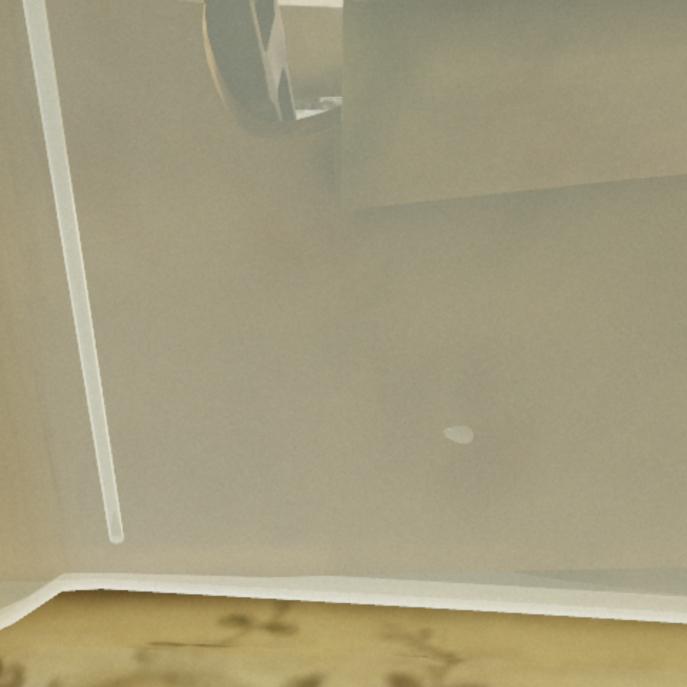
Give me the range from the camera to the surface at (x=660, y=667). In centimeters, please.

18.6

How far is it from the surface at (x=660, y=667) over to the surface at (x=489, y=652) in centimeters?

2.6

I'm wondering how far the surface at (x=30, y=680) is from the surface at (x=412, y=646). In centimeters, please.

6.0

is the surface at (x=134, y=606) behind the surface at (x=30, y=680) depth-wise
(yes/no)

Yes

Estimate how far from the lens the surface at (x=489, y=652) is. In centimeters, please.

18.8

